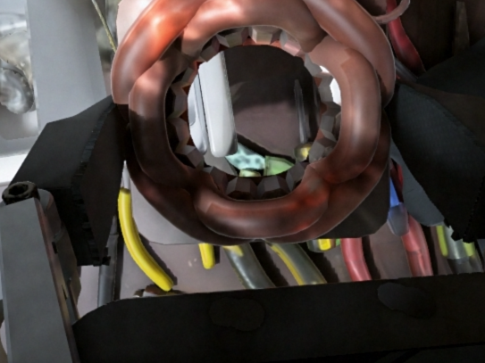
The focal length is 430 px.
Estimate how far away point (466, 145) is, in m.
0.09
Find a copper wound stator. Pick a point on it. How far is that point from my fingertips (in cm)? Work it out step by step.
Where the fingertips would meet: pixel (248, 84), depth ≈ 13.7 cm
Copper wound stator: pixel (350, 202), depth ≈ 10.7 cm
Ahead = object depth - fingertip depth = 10.7 - 13.7 = -3.0 cm
Right of the fingertips ≈ 2.4 cm
Down from the fingertips ≈ 3.4 cm
Straight-line distance = √(ahead² + right² + down²) = √((-3.0)² + 2.4² + 3.4²) = 5.1 cm
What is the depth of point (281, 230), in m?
0.10
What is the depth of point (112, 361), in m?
0.05
